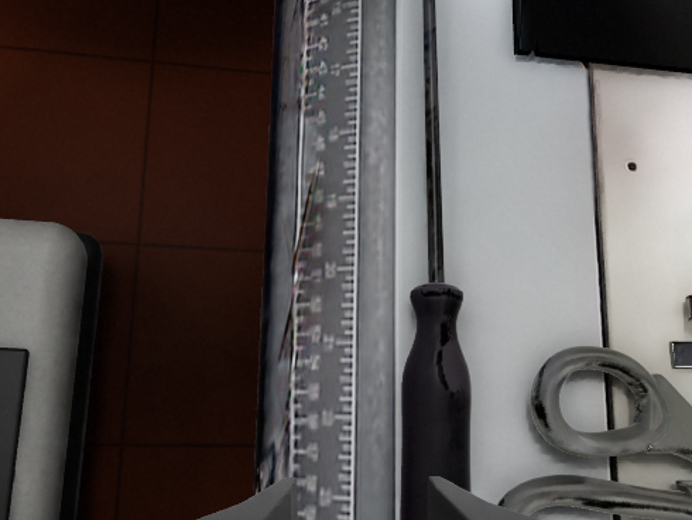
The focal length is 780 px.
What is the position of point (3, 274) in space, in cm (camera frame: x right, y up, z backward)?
(-34.3, -1.5, -78.5)

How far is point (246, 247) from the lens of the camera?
3.396ft

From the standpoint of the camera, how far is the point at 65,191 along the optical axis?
1.004 m

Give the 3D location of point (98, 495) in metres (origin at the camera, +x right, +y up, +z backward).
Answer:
(-0.296, -0.280, -0.945)

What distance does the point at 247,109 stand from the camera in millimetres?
1072

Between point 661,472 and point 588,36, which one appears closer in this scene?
point 661,472

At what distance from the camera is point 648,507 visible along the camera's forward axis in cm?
25.5

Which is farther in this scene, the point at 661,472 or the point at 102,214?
the point at 102,214

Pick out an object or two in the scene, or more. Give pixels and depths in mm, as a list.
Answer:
- black screwdriver [445, 427]: 242 mm
- large grey scissors [657, 431]: 260 mm

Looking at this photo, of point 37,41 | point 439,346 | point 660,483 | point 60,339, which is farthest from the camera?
point 37,41

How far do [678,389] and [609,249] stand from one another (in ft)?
0.182

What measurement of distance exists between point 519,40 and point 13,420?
648 millimetres

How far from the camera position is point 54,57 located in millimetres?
1034

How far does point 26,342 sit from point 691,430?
67.1 centimetres

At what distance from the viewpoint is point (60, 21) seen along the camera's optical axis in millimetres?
1045

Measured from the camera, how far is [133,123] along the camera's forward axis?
1.038 metres

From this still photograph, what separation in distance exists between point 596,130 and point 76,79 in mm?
888

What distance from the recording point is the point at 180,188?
103.3cm
